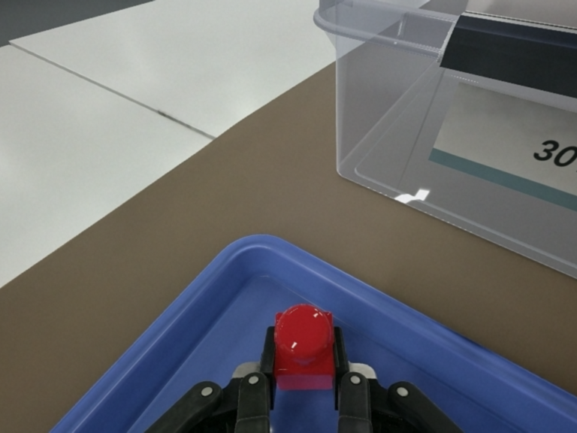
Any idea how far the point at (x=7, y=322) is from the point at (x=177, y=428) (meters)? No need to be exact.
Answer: Just about 0.23m.
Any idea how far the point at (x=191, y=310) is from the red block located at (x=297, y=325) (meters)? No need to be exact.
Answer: Just about 0.10m.
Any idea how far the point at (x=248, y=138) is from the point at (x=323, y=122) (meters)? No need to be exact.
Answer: Just about 0.11m.
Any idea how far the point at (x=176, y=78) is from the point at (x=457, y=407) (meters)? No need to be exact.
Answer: Just about 0.57m.
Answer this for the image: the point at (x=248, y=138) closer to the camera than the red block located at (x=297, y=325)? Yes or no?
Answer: No
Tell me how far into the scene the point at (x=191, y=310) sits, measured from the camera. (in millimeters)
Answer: Roughly 210mm.
